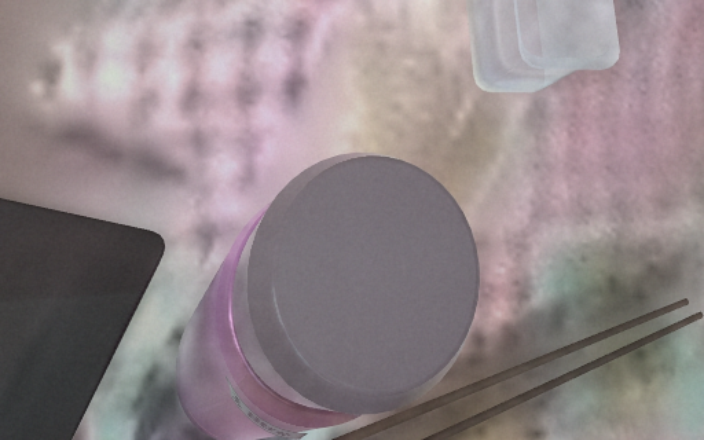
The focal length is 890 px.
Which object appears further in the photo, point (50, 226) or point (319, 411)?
point (50, 226)

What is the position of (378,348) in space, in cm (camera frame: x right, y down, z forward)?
(0.7, 3.3, 22.4)

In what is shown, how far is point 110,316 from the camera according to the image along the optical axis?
1.514 ft

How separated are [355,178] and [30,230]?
0.285 metres

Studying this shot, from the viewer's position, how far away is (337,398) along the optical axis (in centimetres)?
22.6

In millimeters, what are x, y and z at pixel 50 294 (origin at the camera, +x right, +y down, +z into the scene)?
(-156, 39, 457)

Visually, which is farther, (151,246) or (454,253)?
(151,246)

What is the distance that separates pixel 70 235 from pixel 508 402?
0.846ft

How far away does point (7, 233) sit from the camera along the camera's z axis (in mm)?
458

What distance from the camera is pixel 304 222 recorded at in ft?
0.744

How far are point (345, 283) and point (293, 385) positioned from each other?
0.100ft

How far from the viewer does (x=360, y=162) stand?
0.766 ft

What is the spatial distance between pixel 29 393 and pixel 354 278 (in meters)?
0.283

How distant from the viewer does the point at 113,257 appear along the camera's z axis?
1.534 ft

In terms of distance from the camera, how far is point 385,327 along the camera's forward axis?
0.739 feet

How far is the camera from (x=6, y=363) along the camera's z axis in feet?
1.463

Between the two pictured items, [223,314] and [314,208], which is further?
[223,314]
